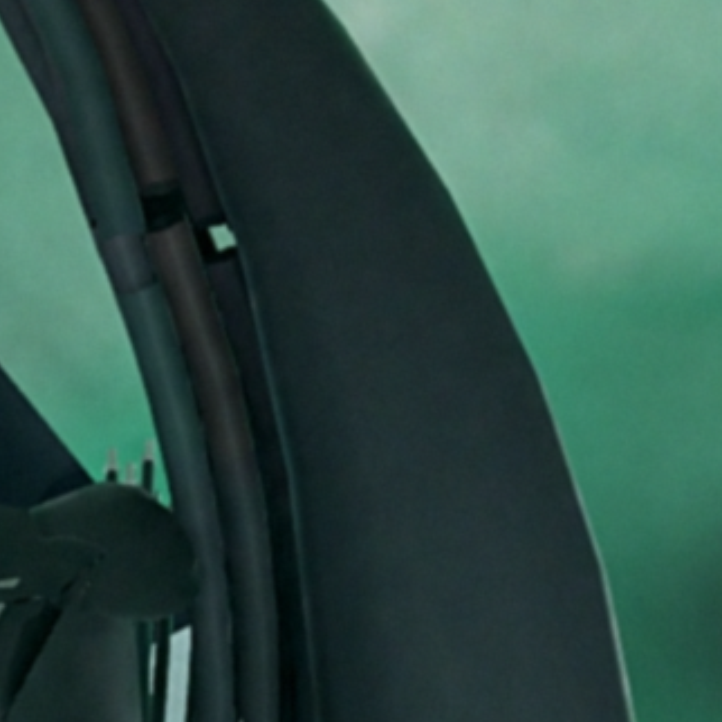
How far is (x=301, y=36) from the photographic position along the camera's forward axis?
98 millimetres

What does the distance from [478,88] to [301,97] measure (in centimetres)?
28.4

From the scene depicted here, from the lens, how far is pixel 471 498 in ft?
0.29

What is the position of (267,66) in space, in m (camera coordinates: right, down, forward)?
(-0.005, -0.017, 0.096)

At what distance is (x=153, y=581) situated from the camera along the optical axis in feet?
0.34

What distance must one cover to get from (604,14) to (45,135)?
128 mm

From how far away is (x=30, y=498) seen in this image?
0.99m

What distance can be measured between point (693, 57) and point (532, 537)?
0.30 meters

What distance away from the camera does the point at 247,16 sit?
9.7 cm

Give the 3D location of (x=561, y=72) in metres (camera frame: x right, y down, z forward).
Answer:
(0.045, -0.064, 0.373)

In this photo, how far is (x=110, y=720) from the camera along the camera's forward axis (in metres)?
0.11

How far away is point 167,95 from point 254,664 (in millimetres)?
41

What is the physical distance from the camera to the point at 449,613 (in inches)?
3.37

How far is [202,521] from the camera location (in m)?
0.11

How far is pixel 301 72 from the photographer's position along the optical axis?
96 mm

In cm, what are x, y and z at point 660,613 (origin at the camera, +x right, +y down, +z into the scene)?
(8.6, 7.2, 46.5)
